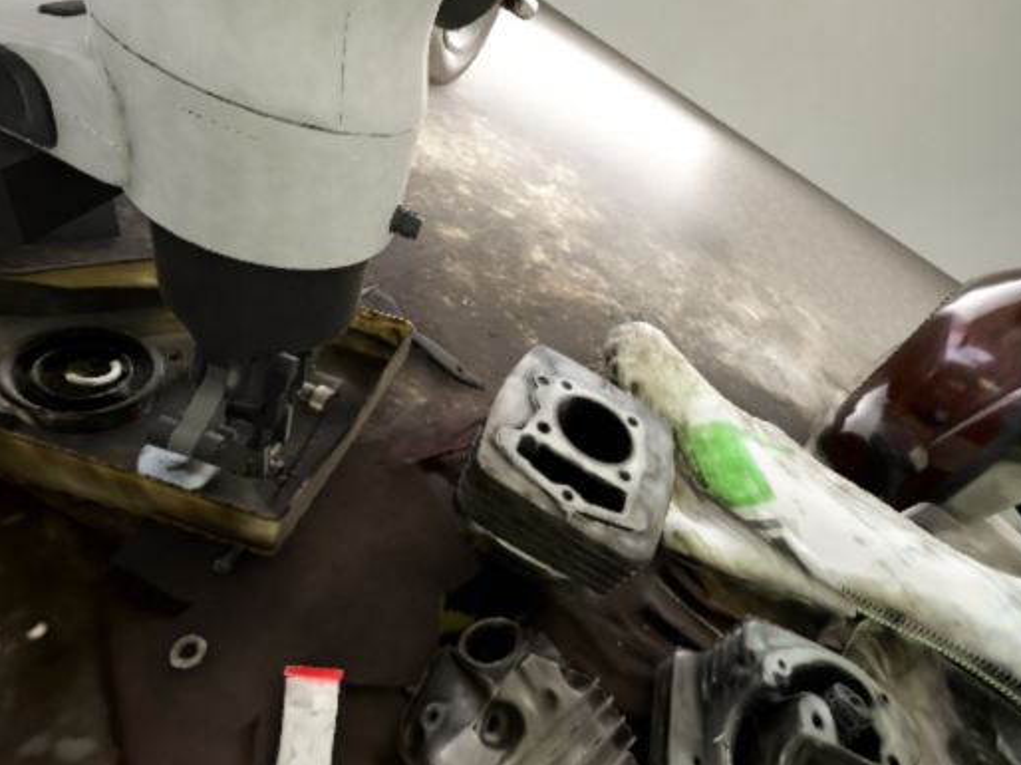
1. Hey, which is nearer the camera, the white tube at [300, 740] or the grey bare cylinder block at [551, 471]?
The white tube.
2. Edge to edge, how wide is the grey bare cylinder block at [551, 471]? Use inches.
5.1 in.
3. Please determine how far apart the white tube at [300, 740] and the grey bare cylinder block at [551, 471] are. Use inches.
7.4 in.
